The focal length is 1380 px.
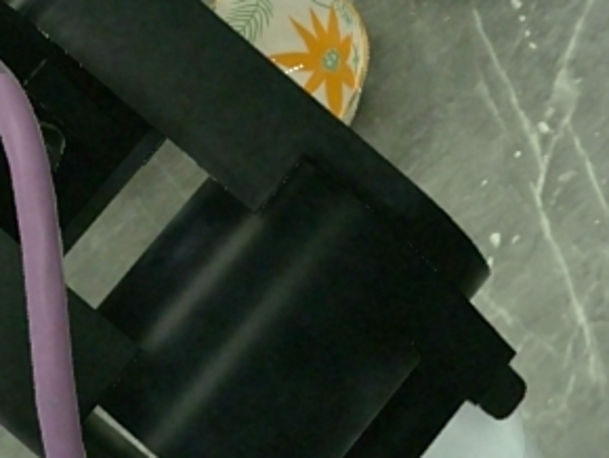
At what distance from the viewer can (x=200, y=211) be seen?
0.958 ft

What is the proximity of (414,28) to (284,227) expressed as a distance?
52.6cm

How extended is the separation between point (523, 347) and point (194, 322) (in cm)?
42.7

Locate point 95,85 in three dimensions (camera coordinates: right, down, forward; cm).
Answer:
(-4.7, -3.2, 30.5)

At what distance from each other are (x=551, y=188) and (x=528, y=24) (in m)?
0.104

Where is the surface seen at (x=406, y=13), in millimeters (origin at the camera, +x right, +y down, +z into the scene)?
(59, -124, 796)

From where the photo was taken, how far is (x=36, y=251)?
0.729 feet

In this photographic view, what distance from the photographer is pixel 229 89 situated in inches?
10.86

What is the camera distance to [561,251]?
0.700 metres

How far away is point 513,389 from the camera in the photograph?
31.3 centimetres

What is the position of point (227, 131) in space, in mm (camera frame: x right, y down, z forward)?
(-15, -20, 276)

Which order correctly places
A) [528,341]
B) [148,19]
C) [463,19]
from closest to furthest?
1. [148,19]
2. [528,341]
3. [463,19]

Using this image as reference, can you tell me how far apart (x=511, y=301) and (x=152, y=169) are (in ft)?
0.758

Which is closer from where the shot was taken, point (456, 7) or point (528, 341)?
point (528, 341)

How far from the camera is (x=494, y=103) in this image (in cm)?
75.0

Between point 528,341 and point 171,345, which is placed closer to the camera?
point 171,345

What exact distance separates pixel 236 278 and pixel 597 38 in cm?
51.1

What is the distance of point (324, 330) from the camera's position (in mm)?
279

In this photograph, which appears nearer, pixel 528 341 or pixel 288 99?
pixel 288 99

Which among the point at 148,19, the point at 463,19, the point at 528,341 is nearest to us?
the point at 148,19

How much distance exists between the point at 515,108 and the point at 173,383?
499 mm

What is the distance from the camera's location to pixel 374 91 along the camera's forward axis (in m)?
0.779

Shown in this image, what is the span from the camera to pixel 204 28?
275 mm
